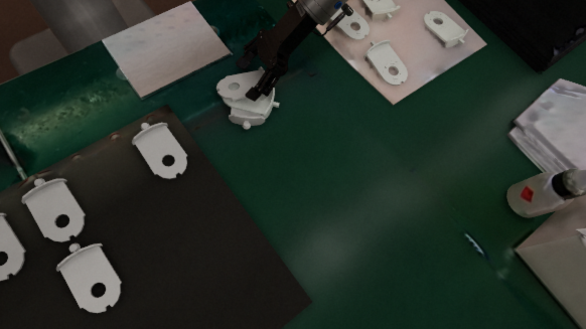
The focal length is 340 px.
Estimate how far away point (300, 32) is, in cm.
48.1
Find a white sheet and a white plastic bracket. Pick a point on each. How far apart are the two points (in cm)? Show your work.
White sheet: at (178, 56), depth ≈ 58.1 cm
White plastic bracket: at (83, 260), depth ≈ 44.5 cm
Offset across the image ≈ 33.0 cm
Depth offset = 58.1 − 44.5 = 13.6 cm
Distance = √(offset across the image² + depth offset²) = √(33.0² + 13.6²) = 35.7 cm
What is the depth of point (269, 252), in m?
0.488
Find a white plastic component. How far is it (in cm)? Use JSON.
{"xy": [380, 9], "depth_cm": 65.5}
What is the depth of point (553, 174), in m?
0.502
